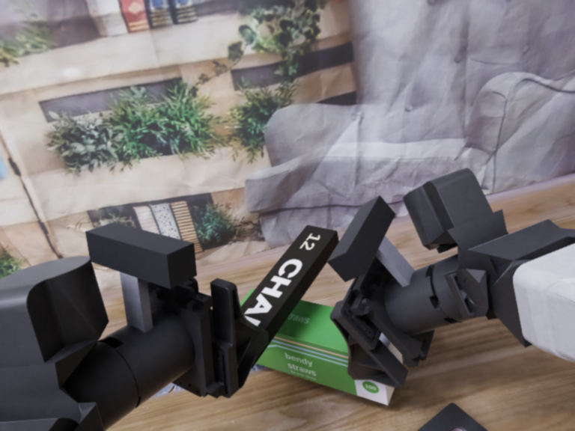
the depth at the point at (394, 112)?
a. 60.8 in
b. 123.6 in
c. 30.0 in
c.
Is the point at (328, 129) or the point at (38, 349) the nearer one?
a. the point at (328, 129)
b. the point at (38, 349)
b.
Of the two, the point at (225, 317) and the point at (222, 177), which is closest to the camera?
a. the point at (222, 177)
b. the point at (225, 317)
b.
